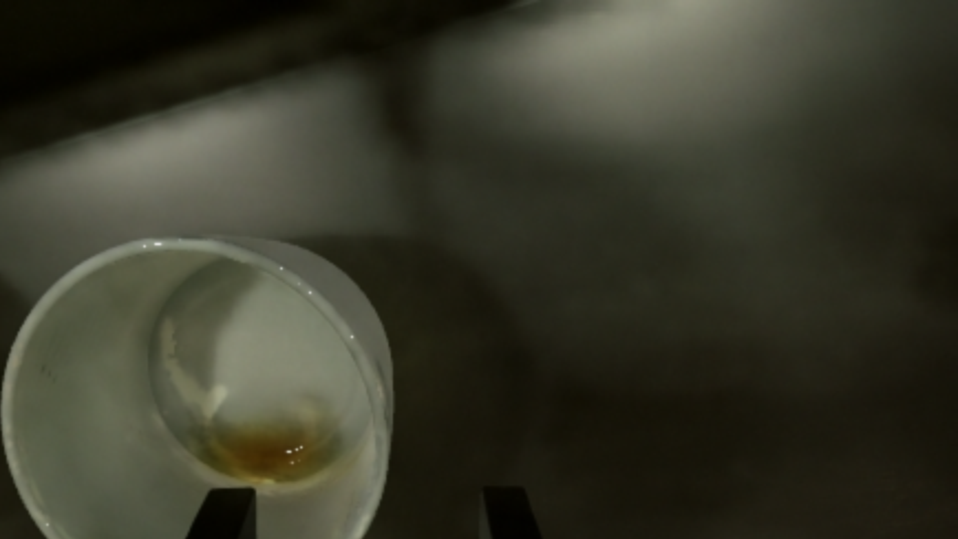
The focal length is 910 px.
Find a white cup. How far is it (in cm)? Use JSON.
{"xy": [166, 332], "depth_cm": 26.4}
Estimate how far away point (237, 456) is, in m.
0.271
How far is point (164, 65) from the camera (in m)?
0.250
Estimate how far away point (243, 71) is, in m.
0.252
